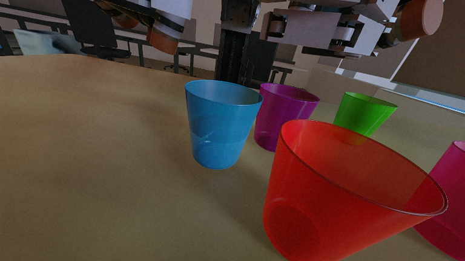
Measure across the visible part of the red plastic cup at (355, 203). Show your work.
Real size ≈ 7.8 cm
Edge pixels: (344, 257), (370, 138)
Size in pixels = √((370 − 344)² + (257 − 138)²) = 122 px
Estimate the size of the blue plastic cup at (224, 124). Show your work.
Real size ≈ 10.4 cm
Edge pixels: (224, 81), (224, 169)
Size in pixels = 169 − 81 = 88 px
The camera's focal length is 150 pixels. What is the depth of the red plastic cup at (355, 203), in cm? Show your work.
Distance from the camera = focal length × real size / size in pixels = 150 × 7.8 / 122 = 9.6 cm
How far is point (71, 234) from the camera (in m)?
0.10
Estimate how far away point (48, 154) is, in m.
0.15
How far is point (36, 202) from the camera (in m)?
0.11
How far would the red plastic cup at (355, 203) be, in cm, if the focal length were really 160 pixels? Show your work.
Distance from the camera = focal length × real size / size in pixels = 160 × 7.8 / 122 = 10.2 cm
